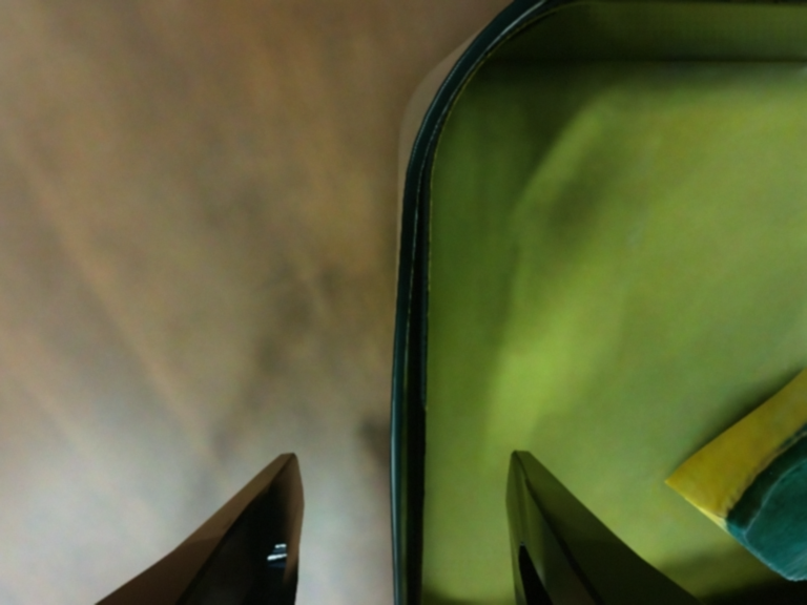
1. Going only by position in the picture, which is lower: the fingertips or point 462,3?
In the picture, the fingertips appear lower than point 462,3.
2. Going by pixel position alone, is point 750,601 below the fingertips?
Yes.
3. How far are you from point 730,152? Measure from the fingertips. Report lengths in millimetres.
The gap is 94 millimetres.
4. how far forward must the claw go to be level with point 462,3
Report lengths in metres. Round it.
About 0.03 metres along the axis.
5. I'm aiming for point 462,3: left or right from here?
The answer is right.
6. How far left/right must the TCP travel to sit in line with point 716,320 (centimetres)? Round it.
From here, 7 centimetres right.
